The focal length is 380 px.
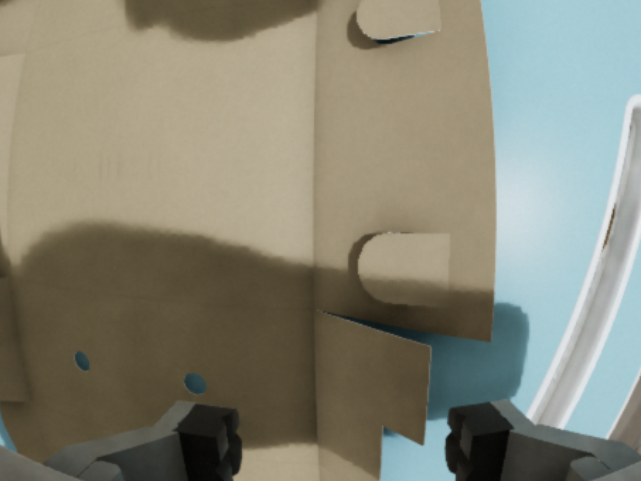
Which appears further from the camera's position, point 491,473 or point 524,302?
point 524,302

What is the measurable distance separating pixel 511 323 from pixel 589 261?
0.040 metres

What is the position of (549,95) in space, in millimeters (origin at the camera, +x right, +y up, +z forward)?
(87, 54, 116)

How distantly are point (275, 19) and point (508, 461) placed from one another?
0.154 m

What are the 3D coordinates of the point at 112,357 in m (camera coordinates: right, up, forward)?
(-0.090, -0.051, 0.140)

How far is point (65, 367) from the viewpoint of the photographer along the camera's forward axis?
0.473 ft

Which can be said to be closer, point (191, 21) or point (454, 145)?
point (454, 145)

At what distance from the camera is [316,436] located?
0.133m

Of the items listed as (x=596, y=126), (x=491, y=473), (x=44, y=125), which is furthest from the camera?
(x=44, y=125)

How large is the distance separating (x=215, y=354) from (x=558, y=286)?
0.132m

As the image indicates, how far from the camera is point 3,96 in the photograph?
0.136m

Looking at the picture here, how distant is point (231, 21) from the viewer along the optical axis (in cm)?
12.5

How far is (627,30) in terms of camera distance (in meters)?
0.108

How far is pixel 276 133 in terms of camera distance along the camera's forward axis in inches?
4.96

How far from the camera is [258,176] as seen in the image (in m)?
0.128

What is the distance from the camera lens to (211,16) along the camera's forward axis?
125 mm

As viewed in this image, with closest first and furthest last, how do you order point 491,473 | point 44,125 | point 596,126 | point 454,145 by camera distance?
point 491,473, point 454,145, point 596,126, point 44,125

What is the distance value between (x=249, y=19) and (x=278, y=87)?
0.105ft

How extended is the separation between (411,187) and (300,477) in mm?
124

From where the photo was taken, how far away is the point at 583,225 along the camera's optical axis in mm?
119

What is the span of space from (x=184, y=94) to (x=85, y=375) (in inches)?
5.17

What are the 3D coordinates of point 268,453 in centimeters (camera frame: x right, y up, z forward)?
(-2.3, -8.7, 13.6)

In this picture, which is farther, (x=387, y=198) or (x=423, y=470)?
(x=423, y=470)
